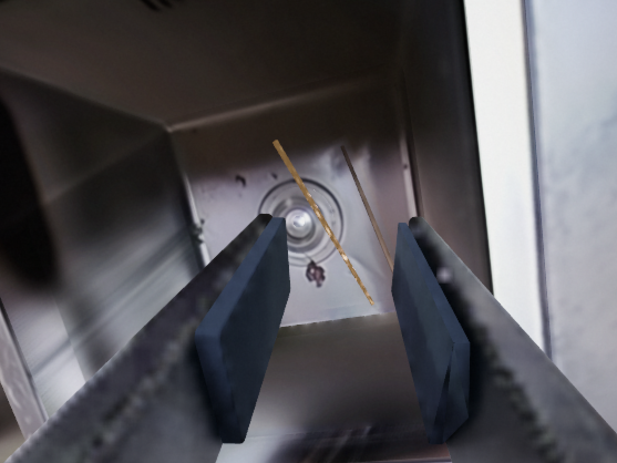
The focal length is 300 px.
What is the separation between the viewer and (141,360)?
0.031 metres

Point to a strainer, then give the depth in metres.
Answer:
(300,234), 0.379 metres

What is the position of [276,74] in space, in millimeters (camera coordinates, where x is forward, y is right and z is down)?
(323, -28, -156)

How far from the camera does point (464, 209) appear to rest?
0.178m

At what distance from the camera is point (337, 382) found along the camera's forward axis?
0.260 m

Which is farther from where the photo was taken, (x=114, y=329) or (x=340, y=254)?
(x=340, y=254)

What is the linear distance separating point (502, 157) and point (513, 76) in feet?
0.119

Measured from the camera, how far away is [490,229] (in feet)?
0.464

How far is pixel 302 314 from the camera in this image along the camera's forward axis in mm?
393

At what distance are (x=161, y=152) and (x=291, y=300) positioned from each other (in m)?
0.242

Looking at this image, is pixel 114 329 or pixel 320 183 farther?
pixel 320 183

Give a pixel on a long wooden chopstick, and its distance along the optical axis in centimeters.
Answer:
[361, 286], 36.1 centimeters

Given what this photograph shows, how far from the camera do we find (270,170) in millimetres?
383

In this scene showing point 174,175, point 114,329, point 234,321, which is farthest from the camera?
point 174,175

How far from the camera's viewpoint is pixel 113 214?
0.315m

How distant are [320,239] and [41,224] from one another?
9.78 inches

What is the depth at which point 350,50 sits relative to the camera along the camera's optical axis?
0.966 ft

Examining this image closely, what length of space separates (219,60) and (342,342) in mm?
306

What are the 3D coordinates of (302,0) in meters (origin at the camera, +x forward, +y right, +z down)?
(0.225, 0.000, -0.159)
